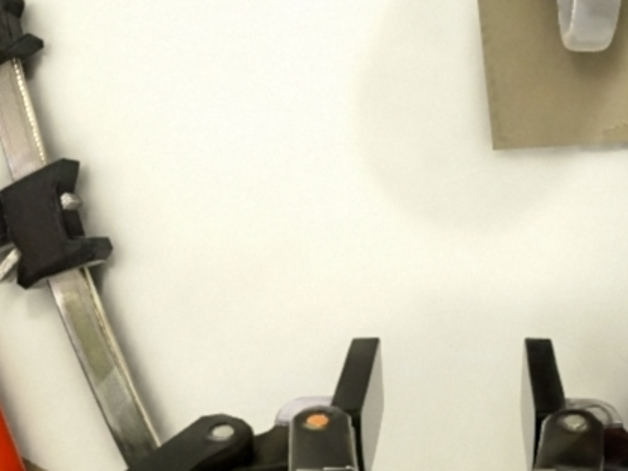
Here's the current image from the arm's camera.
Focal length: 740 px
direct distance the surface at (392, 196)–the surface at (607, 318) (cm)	9
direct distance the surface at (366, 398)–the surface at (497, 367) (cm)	12
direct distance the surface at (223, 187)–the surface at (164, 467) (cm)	17
